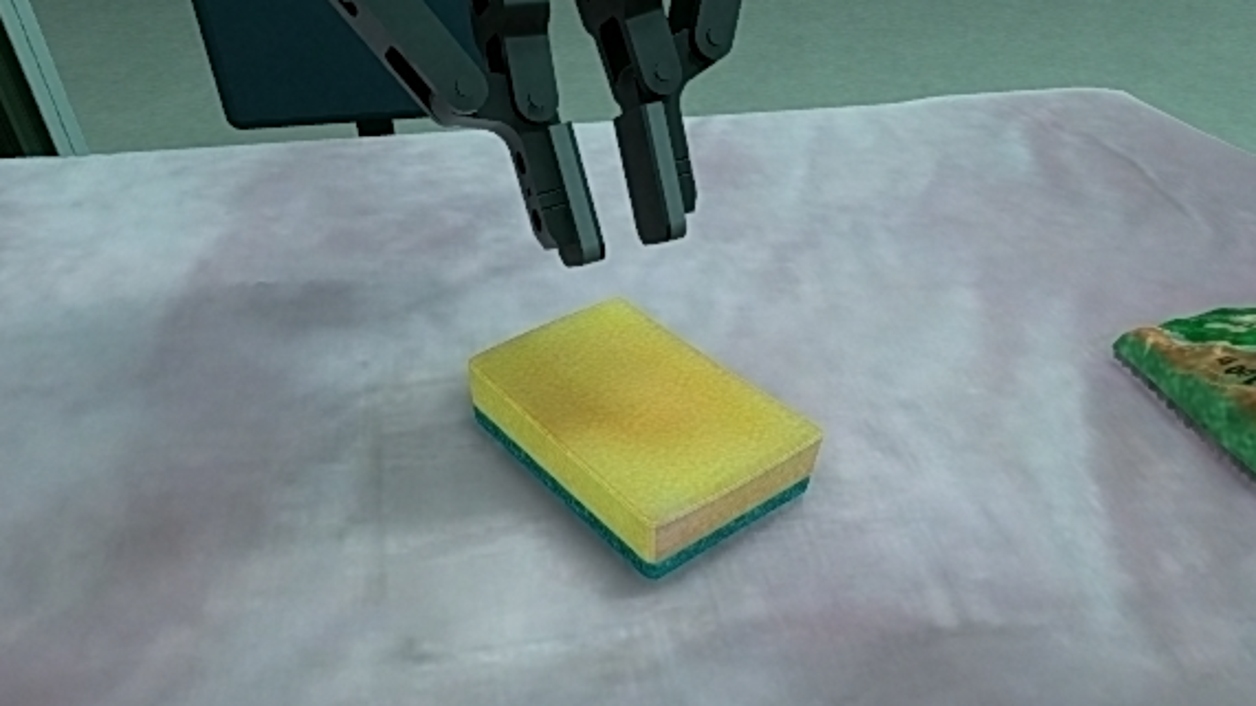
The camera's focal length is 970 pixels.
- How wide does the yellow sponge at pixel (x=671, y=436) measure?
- 2.8 inches
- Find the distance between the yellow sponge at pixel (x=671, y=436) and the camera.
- 11.9 inches
